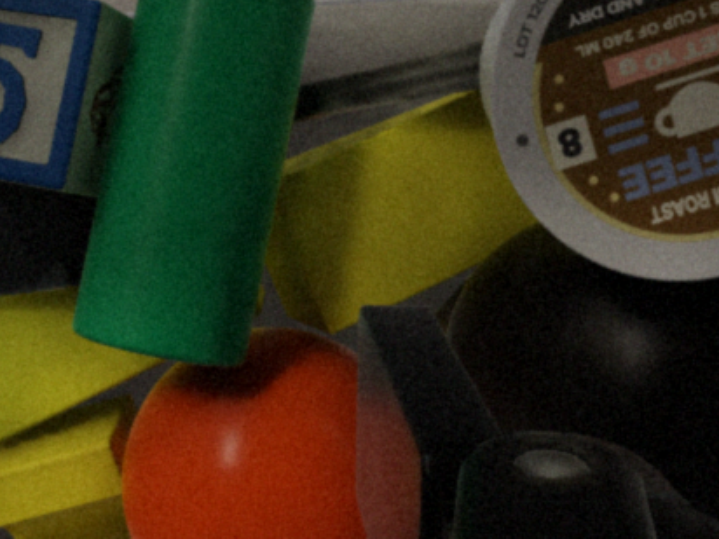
the spot at pixel (513,325) left-right relation to gripper	Right.
the spot at pixel (541,269) left-right relation to gripper	Right.
the spot at pixel (498,412) left-right relation to gripper	Right.
Camera frame vertical offset sign from the tool axis for the green block at pixel (173,178)	Up.
the spot at pixel (498,412) vertical alignment error from the gripper's centerline, hand camera	Down: 26 mm.
forward distance from the jaw tips along the gripper's axis to the spot at pixel (541,269)	61 mm.
the green block at pixel (173,178) distance along gripper axis	61 mm.
